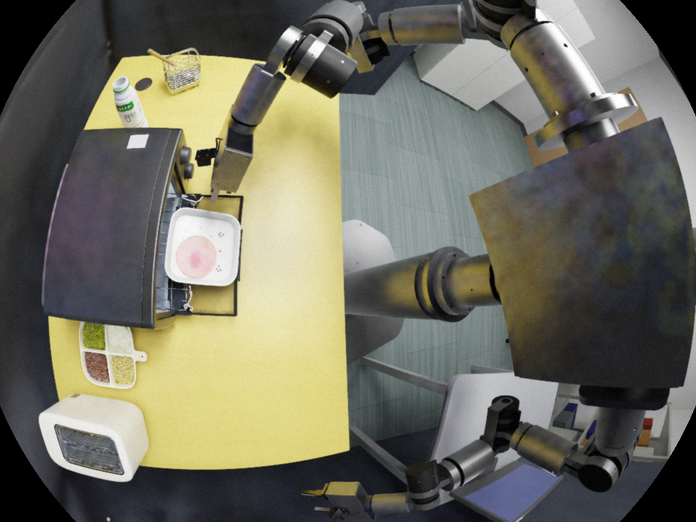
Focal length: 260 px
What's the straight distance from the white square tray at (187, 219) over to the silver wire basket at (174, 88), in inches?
17.8 in

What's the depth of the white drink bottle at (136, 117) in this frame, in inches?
15.5 in

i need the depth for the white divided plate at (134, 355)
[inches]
15.7 in

